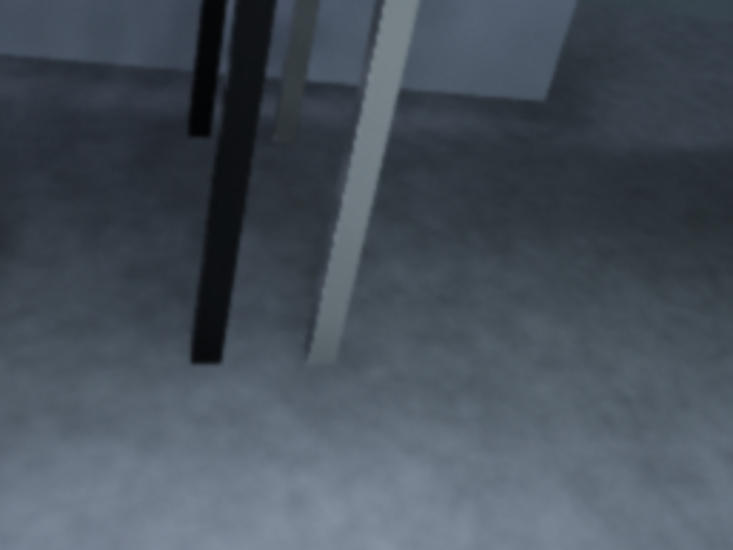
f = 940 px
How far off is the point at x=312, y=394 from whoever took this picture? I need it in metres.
1.32

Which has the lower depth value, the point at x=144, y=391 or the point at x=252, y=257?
point at x=144, y=391

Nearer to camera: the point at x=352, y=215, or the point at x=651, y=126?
point at x=352, y=215

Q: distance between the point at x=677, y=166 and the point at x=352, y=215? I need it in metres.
1.07

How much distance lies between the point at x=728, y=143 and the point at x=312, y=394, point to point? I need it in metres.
1.31

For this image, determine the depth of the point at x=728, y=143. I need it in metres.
2.13

